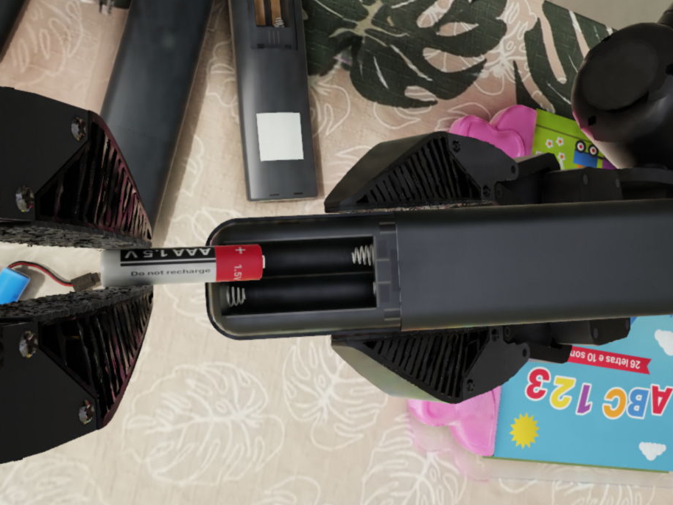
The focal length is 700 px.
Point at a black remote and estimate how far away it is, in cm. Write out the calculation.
Pixel: (259, 102)
Edges: (234, 74), (306, 67)
Apparent size = √((306 − 234)² + (74 − 67)²) = 72 px
Actual size ≈ 4.7 cm
Distance = focal length × actual size / apparent size = 700 × 4.7 / 72 = 45.7 cm
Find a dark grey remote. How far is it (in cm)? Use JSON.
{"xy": [159, 92], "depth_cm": 41.8}
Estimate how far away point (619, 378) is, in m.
0.543
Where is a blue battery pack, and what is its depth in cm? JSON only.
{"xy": [17, 280], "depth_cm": 38.8}
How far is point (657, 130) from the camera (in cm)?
40.0
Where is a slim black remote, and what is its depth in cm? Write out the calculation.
Pixel: (302, 279)
Edges: (476, 207), (482, 325)
Apparent size = √((482 − 476)² + (325 − 207)²) = 118 px
Actual size ≈ 3.7 cm
Distance = focal length × actual size / apparent size = 700 × 3.7 / 118 = 21.9 cm
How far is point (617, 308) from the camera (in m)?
0.223
